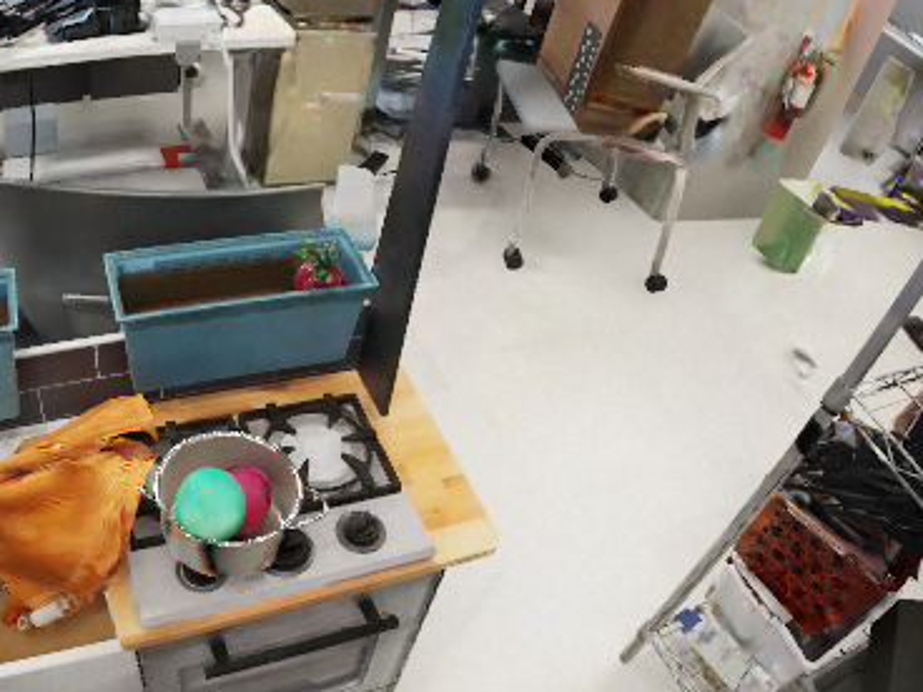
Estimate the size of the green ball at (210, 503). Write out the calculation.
Physical size ≈ 5.7 cm
Edge pixels: (210, 468), (210, 538)
Size in the image = 538 − 468 = 70 px
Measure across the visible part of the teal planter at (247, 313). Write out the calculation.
Physical size ≈ 14.4 cm
Edge pixels: (235, 238), (257, 373)
Size in the image = √((257 − 235)² + (373 − 238)²) = 137 px
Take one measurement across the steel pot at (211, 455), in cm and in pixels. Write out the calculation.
Physical size ≈ 13.5 cm
Edge pixels: (178, 443), (276, 558)
Size in the image = √((276 − 178)² + (558 − 443)²) = 151 px
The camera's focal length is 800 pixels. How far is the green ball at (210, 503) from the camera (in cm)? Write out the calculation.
Distance = focal length × physical size ÷ size in the image = 800 × 5.7 ÷ 70 = 65.1 cm
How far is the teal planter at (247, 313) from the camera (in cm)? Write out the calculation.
Distance = focal length × physical size ÷ size in the image = 800 × 14.4 ÷ 137 = 84.1 cm
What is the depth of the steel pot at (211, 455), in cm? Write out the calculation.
Distance = focal length × physical size ÷ size in the image = 800 × 13.5 ÷ 151 = 71.5 cm
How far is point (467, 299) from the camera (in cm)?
205.5
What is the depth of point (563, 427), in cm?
181.3
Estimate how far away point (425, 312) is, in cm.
198.0
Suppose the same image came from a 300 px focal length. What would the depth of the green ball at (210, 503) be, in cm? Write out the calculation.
Distance = focal length × physical size ÷ size in the image = 300 × 5.7 ÷ 70 = 24.4 cm
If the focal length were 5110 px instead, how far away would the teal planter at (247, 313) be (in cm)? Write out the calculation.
Distance = focal length × physical size ÷ size in the image = 5110 × 14.4 ÷ 137 = 537.1 cm
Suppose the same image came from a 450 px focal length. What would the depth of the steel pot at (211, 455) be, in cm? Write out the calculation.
Distance = focal length × physical size ÷ size in the image = 450 × 13.5 ÷ 151 = 40.2 cm
